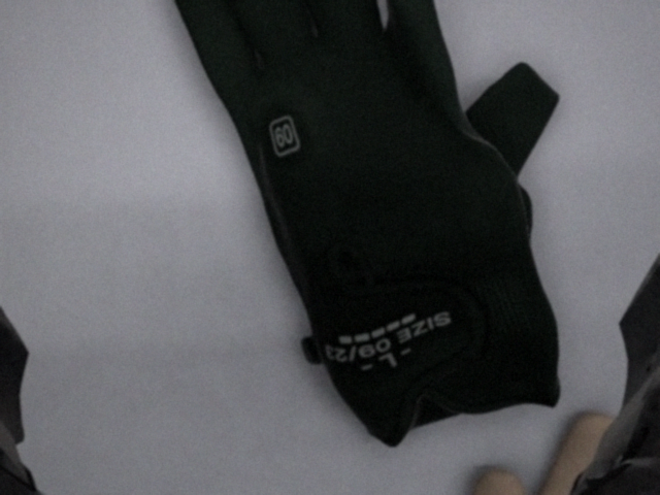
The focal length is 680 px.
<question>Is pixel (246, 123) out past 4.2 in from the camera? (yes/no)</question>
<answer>yes</answer>
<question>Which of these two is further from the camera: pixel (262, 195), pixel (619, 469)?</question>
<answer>pixel (262, 195)</answer>
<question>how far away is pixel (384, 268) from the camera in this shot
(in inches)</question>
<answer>9.0</answer>
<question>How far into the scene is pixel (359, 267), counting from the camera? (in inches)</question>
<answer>9.0</answer>
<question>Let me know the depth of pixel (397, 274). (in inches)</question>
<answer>9.1</answer>
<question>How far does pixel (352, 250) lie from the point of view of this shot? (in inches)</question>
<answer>8.9</answer>
